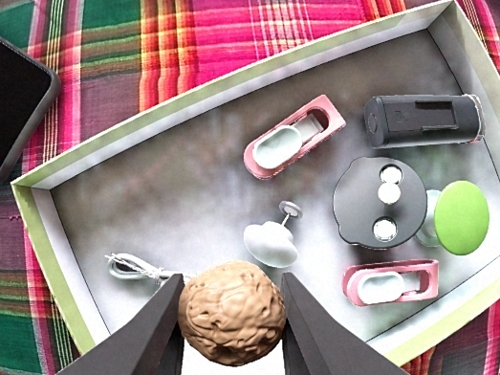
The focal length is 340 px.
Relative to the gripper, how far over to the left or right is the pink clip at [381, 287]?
72 millimeters to the right or so.
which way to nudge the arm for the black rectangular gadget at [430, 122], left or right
The black rectangular gadget at [430, 122]? right.
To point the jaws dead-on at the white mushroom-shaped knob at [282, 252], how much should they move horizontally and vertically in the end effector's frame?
Move the gripper 21 millimeters to the right and 11 millimeters down.
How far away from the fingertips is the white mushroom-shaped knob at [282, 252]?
approx 40 millimeters
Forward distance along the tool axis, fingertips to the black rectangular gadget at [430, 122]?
67 millimeters ahead.
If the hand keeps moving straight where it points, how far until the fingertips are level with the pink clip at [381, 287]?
It's 27 millimeters.
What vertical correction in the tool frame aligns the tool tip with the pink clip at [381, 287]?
It's 30 millimeters down.
